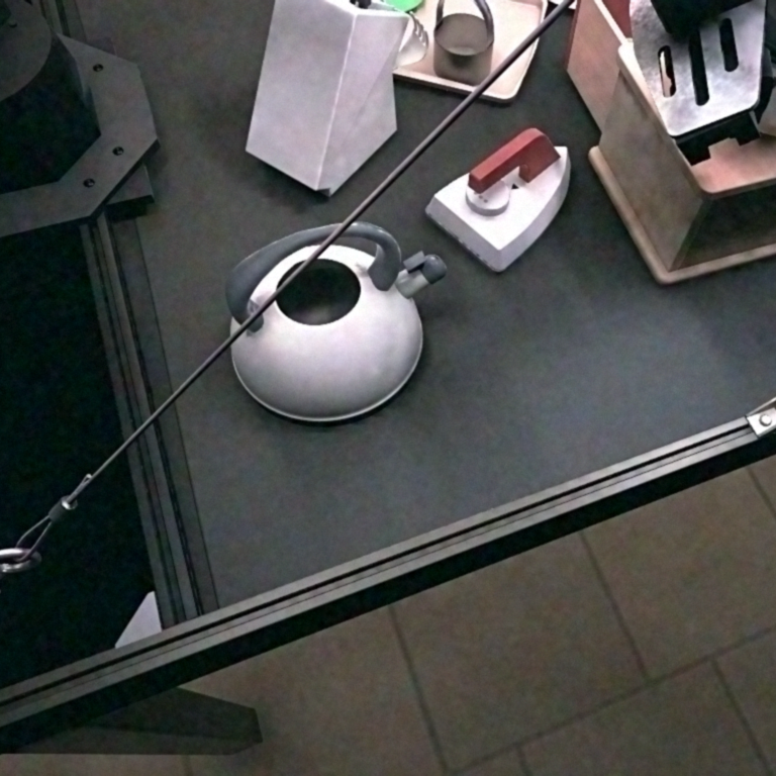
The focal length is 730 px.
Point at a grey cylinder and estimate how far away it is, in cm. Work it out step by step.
Position in the image: (451, 63)
Opposite edges: (433, 43), (493, 43)
Apparent size = 493 - 433 = 60 px
Real size ≈ 5.2 cm
Distance = focal length * real size / apparent size = 730 * 5.2 / 60 = 63.3 cm
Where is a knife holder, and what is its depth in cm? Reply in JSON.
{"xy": [342, 54], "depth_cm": 51.4}
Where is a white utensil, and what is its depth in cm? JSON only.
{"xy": [409, 54], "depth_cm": 57.0}
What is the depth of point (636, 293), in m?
0.574
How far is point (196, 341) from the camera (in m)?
0.525
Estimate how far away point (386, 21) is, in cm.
53.3
